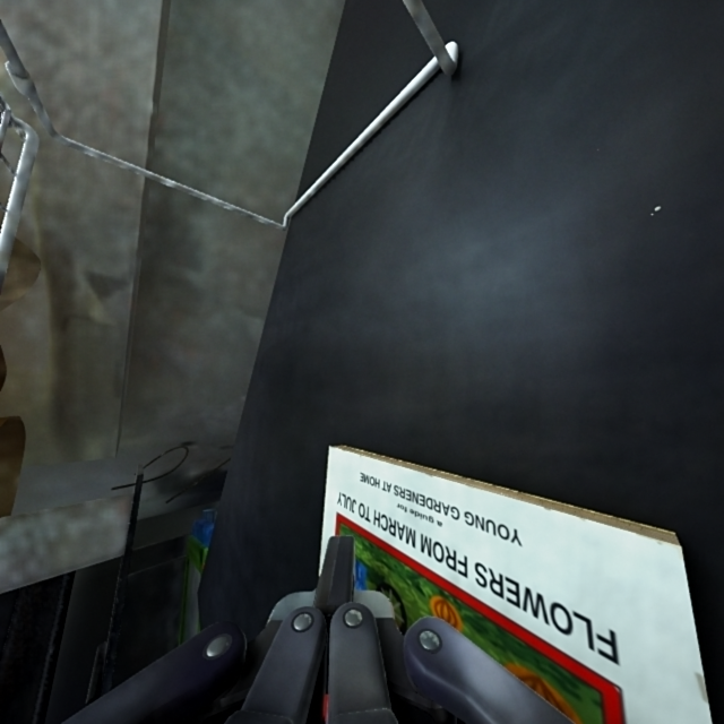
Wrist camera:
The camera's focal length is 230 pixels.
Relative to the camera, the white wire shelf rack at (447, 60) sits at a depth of 11.6cm.
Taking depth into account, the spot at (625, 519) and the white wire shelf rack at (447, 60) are 20.0cm apart.
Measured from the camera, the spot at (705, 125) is 6.1cm away.
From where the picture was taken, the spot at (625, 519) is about 6.2cm away.
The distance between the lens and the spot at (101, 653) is 51.0cm.
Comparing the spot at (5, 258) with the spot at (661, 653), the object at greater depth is the spot at (5, 258).
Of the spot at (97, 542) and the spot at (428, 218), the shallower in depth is the spot at (428, 218).
